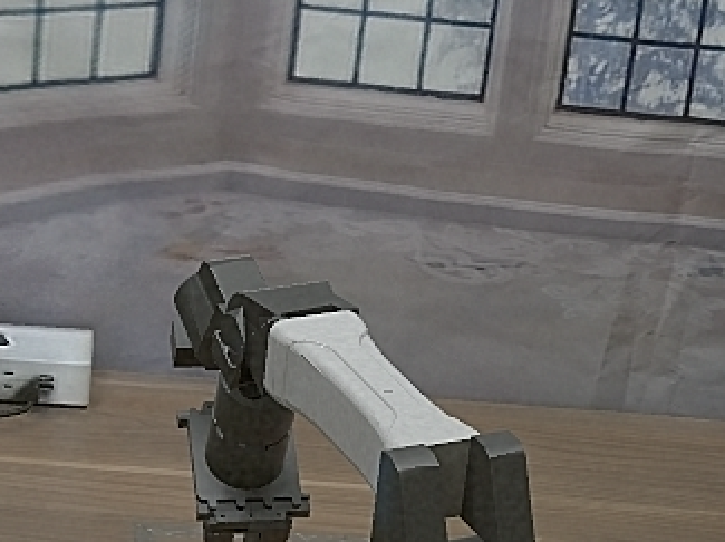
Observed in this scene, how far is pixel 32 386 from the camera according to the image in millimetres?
2915

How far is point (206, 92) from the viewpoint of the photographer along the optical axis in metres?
2.866

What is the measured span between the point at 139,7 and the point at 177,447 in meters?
0.387

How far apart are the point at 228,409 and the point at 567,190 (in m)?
0.731

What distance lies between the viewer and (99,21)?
9.305ft

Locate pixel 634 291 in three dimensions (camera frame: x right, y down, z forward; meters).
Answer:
(0.243, 0.018, 2.962)

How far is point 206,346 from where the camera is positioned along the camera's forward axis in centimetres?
228.1

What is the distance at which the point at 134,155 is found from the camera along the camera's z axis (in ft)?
9.546

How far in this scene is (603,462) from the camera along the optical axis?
2.937 m

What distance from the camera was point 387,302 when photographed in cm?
296.5

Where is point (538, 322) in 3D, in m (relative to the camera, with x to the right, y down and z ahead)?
(0.158, 0.046, 2.977)

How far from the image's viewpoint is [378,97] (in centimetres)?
286.4

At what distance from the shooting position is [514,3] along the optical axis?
2.831m

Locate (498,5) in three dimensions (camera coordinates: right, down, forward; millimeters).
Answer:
(117, -228, 2831)
